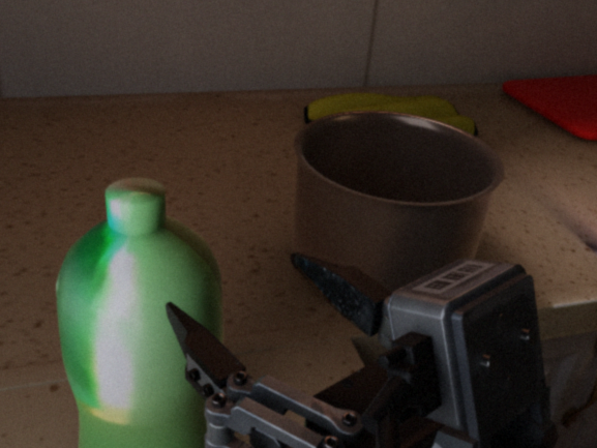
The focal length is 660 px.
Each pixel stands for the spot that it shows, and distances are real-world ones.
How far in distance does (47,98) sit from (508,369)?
0.962 meters

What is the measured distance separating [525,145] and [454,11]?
0.960 feet

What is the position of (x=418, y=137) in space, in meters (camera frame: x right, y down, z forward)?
(0.135, -0.097, 0.736)

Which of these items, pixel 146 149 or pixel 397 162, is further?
pixel 146 149

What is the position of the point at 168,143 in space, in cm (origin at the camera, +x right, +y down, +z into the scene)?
(-18.2, -11.3, 92.0)

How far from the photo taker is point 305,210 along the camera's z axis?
0.634m

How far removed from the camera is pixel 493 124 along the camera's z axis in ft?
3.521

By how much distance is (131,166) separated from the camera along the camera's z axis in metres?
0.856

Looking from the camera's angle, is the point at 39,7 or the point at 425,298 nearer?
the point at 425,298

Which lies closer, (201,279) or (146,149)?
(201,279)

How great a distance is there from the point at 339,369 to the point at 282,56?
668 millimetres

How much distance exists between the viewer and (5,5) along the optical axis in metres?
0.937

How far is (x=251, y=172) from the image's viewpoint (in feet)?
2.848

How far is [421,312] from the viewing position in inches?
7.53

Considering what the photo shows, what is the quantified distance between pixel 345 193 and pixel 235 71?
22.60 inches

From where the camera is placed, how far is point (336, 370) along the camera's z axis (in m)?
0.571

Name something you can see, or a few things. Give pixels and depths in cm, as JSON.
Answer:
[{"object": "red board", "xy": [548, 97], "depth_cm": 115.6}]

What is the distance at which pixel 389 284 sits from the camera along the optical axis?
0.614 meters
